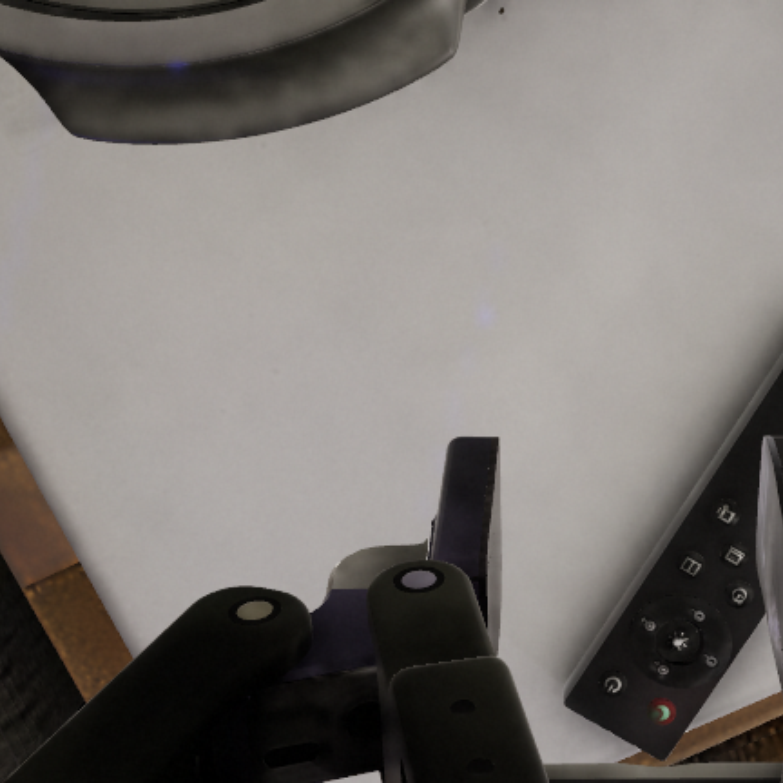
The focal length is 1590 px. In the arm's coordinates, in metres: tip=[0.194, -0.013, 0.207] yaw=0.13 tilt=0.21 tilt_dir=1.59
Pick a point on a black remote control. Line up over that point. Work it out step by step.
Black remote control: pixel (716, 588)
Where the gripper would land: (574, 248)
Offset right in the image ~ 0.044 m
Offset up in the image ~ -0.106 m
Image right, in the arm's axes = (cos(yaw), sin(yaw)) = (cos(0.13), sin(0.13)) = (0.992, 0.130)
Image up, in the arm's axes = (-sin(yaw), cos(yaw)) = (-0.130, 0.992)
Move = offset right * image right + offset up * image up = 0.044 * (0.992, 0.130) + (-0.106) * (-0.130, 0.992) = (0.057, -0.099) m
New position = tip + move = (0.194, -0.013) + (0.057, -0.099) = (0.251, -0.112) m
Distance to move = sqrt(0.057**2 + (-0.099)**2) = 0.114 m
Already lined up (within 0.02 m)? 0.114 >= 0.02, so no
